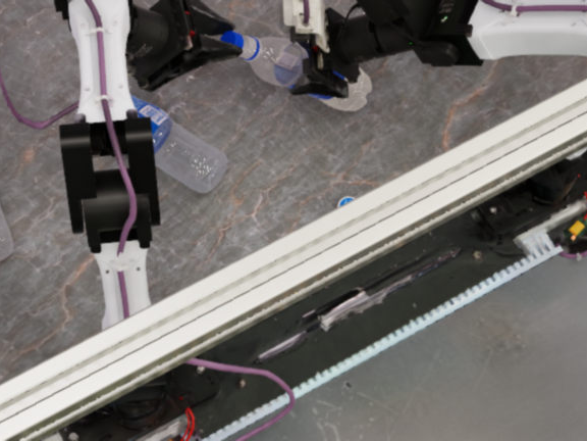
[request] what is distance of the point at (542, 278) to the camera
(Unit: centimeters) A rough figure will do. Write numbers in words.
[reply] one hundred eighty-eight centimetres
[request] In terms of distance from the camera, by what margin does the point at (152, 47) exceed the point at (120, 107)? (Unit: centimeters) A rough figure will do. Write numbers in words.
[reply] twenty-three centimetres
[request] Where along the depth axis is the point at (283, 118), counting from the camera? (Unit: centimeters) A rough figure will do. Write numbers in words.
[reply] one hundred ninety-six centimetres
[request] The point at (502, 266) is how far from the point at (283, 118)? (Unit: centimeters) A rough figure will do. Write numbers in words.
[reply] thirty-six centimetres
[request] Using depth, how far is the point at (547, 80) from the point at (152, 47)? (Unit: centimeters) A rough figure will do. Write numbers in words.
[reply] sixty-two centimetres
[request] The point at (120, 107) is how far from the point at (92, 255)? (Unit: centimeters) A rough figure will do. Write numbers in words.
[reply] forty-six centimetres
